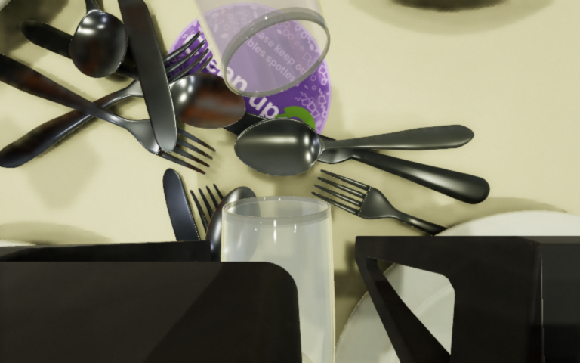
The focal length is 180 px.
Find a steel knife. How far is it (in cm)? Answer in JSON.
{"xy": [157, 103], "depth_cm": 12.3}
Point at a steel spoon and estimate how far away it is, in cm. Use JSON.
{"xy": [94, 32], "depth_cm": 12.6}
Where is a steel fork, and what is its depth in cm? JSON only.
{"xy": [375, 203], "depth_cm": 13.6}
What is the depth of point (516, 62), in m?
0.134
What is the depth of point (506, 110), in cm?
13.6
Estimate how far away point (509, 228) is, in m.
0.117
